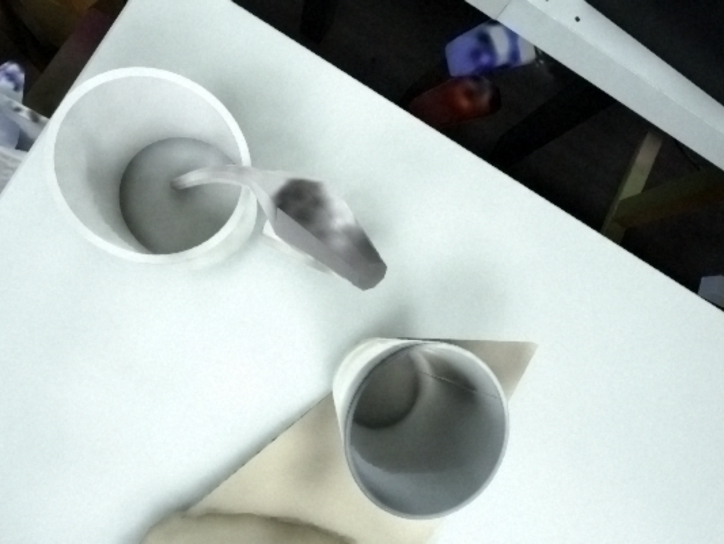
The segment joining the white furniture at x=667, y=91 and the point at x=637, y=397 has a length of 284 millimeters.
The actual distance between the point at x=223, y=201 and the white mug at x=184, y=127 is close to 39 millimeters.
Comparing the grey cup at x=442, y=456 with the white furniture at x=667, y=91, the nearer to the camera is the grey cup.
Looking through the camera, the white mug at x=184, y=127 is about 229 millimeters away.
Between the grey cup at x=442, y=456 and the point at x=371, y=246, the distance is 114 millimeters.
Relative to the camera, the point at x=223, y=201 sits at a depth of 249 millimeters.
The distance from the point at x=382, y=505 to the point at x=563, y=29 is 411 millimeters.
The range from the camera to the point at x=74, y=45 is 792 millimeters.
